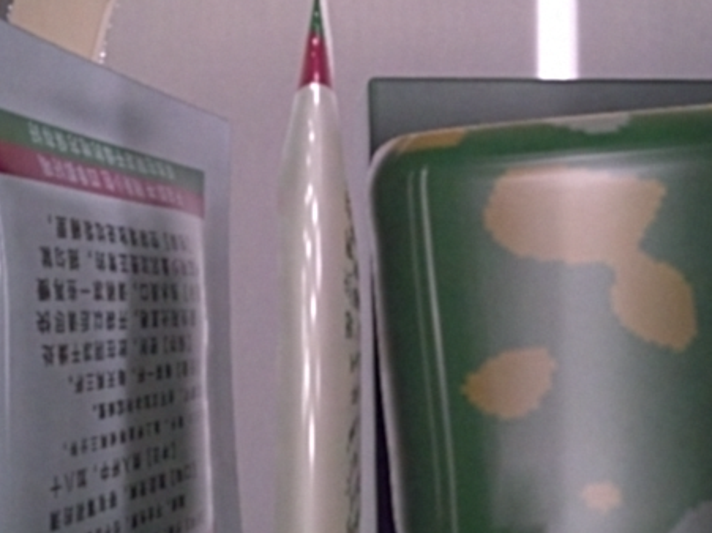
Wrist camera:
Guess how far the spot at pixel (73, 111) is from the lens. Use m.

roughly 0.122 metres

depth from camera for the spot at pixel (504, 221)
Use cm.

roughly 13.1 centimetres

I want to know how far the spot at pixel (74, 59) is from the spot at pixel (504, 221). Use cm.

roughly 5.3 centimetres

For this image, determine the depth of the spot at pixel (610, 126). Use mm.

roughly 136 millimetres

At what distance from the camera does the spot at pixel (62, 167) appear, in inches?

roughly 4.6 inches

